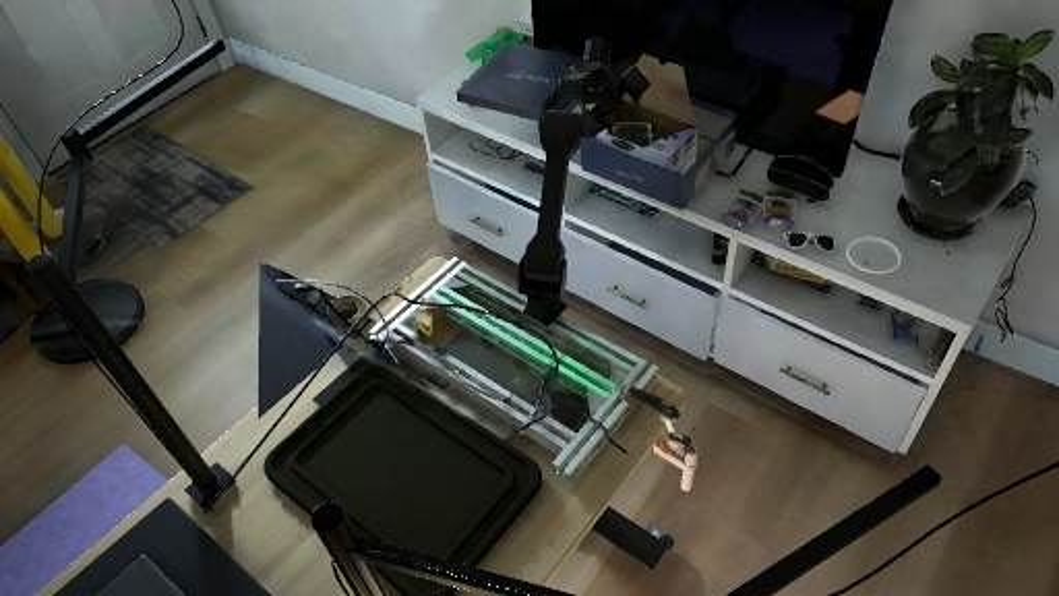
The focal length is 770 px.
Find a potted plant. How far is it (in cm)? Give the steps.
Pixel: (954, 170)
Opposite edges: (952, 229), (998, 33)
Span in pixels = √((998 − 952)² + (229 − 33)²) = 201 px
Actual span ≈ 44.1 cm
Depth = focal length × actual span ÷ span in pixels = 770 × 44.1 ÷ 201 = 168.9 cm
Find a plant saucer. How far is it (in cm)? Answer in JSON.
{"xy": [964, 232], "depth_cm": 179.3}
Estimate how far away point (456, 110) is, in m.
2.308
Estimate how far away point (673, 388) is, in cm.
143.5
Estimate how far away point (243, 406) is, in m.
2.361
